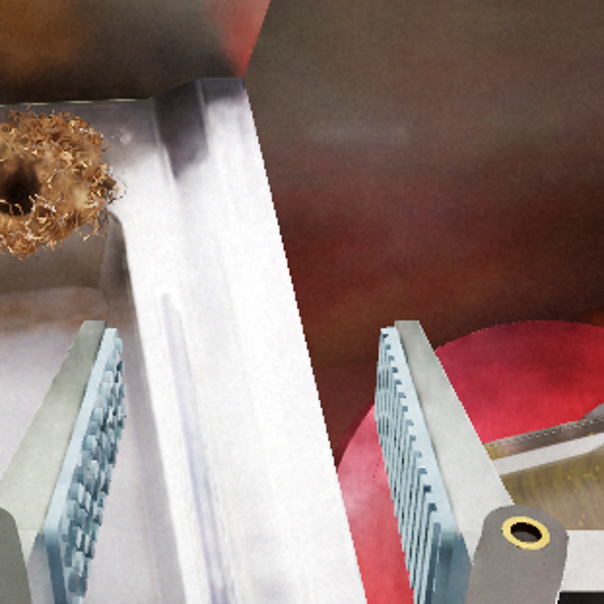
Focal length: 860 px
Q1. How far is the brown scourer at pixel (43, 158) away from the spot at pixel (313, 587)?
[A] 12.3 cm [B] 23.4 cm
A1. B

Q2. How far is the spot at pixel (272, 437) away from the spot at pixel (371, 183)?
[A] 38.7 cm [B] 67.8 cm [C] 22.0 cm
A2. A

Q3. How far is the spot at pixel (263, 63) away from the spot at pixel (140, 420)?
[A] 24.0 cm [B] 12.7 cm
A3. A

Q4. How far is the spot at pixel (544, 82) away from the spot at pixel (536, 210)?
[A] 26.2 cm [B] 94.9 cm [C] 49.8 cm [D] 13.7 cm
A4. A

